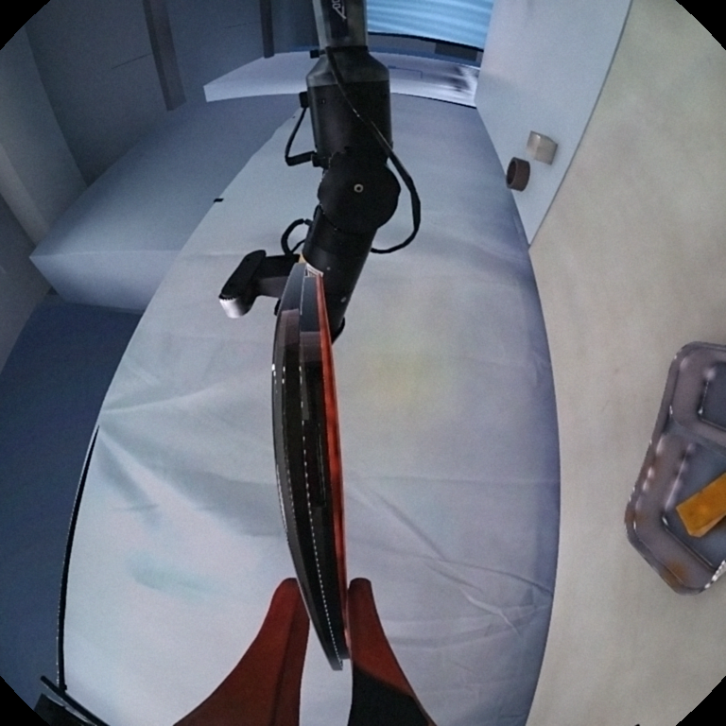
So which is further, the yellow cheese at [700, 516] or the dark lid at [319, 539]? the yellow cheese
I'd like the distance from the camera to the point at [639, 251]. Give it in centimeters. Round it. 34 centimetres
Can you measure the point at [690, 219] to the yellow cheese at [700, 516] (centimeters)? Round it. 33 centimetres
